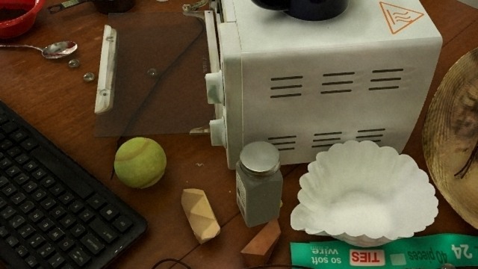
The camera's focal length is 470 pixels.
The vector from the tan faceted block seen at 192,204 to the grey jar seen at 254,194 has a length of 0.09 metres.
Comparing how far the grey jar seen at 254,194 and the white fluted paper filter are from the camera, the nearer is the grey jar.
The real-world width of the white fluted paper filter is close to 0.16 metres.
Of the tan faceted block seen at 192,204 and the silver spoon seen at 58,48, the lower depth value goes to the tan faceted block.
